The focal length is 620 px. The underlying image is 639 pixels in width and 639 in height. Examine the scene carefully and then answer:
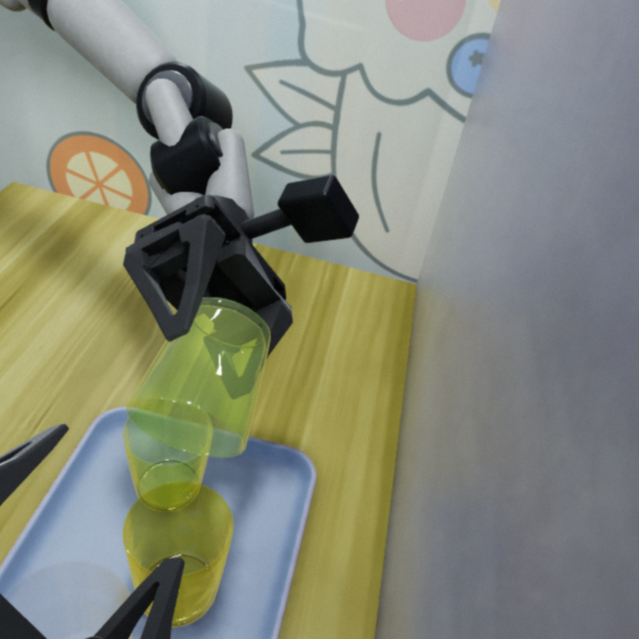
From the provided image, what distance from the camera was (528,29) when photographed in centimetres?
43.9

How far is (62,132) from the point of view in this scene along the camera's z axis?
85.3cm

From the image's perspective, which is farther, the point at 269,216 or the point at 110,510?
the point at 110,510

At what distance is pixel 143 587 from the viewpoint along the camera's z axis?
0.311 meters

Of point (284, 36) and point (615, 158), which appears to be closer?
point (615, 158)

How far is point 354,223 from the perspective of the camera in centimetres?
42.8

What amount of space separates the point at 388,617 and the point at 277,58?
61.0 centimetres

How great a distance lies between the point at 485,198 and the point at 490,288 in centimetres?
11.9

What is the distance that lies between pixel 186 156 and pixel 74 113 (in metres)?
0.448

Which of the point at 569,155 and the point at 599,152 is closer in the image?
the point at 599,152

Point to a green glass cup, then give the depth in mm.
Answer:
(201, 418), 396 mm

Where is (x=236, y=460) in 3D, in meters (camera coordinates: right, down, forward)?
(-0.079, 0.135, 0.591)

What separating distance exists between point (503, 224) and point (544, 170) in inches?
2.77

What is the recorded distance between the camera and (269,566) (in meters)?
0.515

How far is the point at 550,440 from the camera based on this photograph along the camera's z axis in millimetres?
203

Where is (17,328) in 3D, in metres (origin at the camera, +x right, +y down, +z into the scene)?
(-0.330, 0.010, 0.683)

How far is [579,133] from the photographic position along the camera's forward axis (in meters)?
0.253

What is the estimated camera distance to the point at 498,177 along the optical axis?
418 mm
